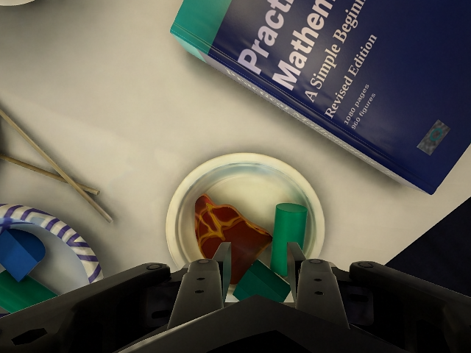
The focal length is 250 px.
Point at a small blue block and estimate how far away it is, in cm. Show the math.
Pixel: (20, 251)
Endpoints: (2, 233), (35, 266)
Apparent span = √((35 - 2)² + (266 - 233)²) = 47 px
True span ≈ 4.3 cm
Distance = focal length × true span / apparent span = 250 × 4.3 / 47 = 22.9 cm
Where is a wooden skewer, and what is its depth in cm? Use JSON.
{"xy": [24, 165], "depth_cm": 22.7}
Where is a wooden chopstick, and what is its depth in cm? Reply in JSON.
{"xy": [68, 177], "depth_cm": 22.6}
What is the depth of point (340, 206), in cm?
24.3
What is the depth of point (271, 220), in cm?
24.2
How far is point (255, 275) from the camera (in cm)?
21.4
